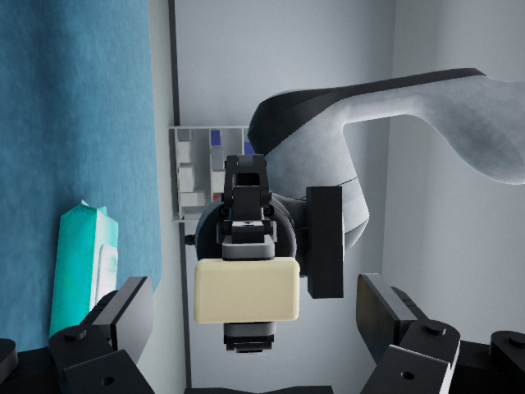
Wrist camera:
You point straight at the yellow block after moving 1.5 centimeters left and 0.2 centimeters up.
Between the spot at pixel <55, 316> and the spot at pixel <37, 18>, the end-of-arm tool is nearest to the spot at pixel <55, 316>.
The sideways and vertical offset from the gripper's axis to the spot at pixel <3, 170> is 21.1 centimeters left and 2.4 centimeters up.
